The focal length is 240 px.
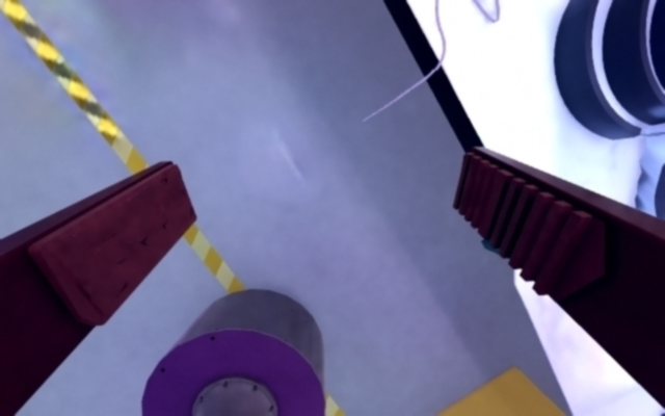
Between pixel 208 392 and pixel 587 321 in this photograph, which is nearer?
pixel 587 321

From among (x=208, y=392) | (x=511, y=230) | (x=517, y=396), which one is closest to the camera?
(x=511, y=230)

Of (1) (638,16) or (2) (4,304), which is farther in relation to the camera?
(1) (638,16)

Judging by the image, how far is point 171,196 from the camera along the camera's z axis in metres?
0.073

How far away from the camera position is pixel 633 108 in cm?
24.3

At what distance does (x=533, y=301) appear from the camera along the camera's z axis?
0.275 m

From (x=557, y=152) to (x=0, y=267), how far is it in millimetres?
369

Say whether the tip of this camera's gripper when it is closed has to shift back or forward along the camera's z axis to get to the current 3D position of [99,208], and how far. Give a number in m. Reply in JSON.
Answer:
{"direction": "back", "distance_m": 0.032}

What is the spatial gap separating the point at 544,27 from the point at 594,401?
0.441 metres

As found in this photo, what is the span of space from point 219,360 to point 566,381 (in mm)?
794

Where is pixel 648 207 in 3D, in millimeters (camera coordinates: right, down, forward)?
(333, -1, 252)

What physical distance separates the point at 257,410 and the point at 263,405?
0.080ft

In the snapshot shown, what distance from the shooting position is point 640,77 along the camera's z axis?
0.223 m

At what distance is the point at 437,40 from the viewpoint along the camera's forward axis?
0.232 metres

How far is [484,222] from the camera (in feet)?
0.227

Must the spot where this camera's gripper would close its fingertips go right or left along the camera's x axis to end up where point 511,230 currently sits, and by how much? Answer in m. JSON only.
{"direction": "right", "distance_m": 0.047}

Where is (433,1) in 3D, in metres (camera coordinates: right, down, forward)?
(0.096, -0.196, 0.227)

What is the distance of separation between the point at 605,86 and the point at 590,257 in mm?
340

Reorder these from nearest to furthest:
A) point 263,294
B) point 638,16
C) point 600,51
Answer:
point 638,16, point 600,51, point 263,294

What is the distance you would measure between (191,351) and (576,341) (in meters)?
0.866

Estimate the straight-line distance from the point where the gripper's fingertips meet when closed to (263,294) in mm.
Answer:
937

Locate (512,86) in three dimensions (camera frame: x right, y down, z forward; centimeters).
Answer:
(18.3, -12.3, 24.2)

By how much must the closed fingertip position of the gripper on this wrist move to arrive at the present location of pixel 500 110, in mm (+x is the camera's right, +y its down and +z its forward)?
(175, -92, 162)

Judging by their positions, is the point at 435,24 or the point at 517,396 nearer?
the point at 435,24

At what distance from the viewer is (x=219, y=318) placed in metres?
0.767

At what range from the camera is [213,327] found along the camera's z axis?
28.54 inches

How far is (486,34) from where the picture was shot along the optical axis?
0.768ft
